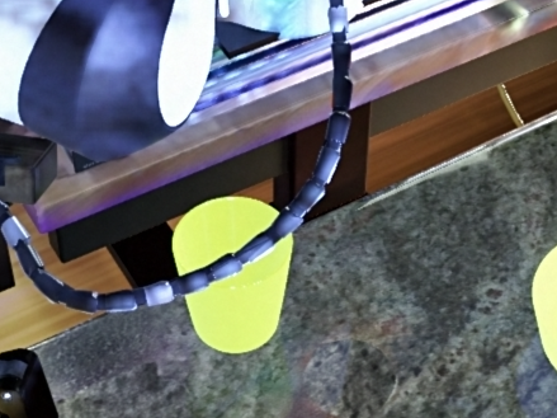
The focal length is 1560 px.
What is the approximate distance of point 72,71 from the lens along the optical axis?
0.634 meters

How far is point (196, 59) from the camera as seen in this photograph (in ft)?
2.179

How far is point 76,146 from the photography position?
662mm

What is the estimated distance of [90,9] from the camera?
0.631m

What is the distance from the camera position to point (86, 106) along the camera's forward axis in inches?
25.20

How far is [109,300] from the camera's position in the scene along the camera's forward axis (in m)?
0.705

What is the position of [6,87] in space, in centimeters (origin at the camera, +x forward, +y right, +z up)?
(65.6, -11.5, 5.2)

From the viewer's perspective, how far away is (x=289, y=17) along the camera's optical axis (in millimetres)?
1341

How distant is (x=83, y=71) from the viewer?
63.2cm

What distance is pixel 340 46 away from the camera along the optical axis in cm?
71.7

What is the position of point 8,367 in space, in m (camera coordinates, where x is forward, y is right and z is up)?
(0.762, -0.134, -0.078)
